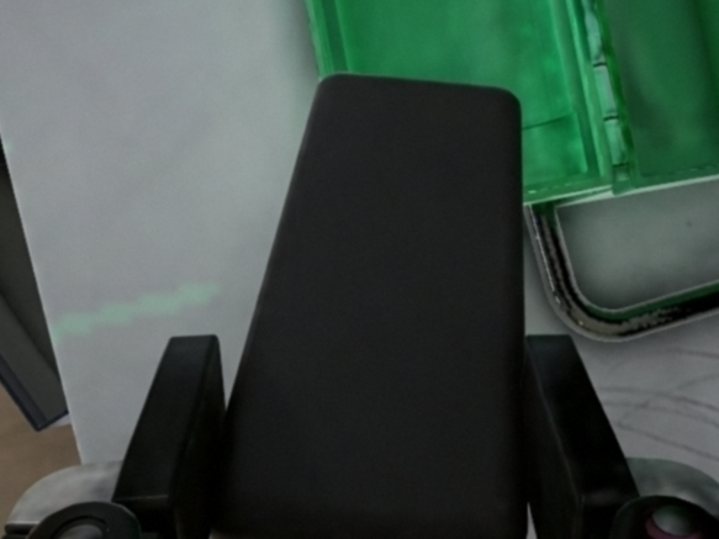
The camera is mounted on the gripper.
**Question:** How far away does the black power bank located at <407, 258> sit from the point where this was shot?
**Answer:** 145 millimeters

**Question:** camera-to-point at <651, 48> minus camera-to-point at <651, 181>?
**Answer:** 68 millimeters

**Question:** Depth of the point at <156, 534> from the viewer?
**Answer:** 93 millimeters

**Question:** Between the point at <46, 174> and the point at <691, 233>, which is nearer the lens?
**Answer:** The point at <46, 174>

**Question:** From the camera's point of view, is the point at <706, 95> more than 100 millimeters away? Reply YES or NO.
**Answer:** YES

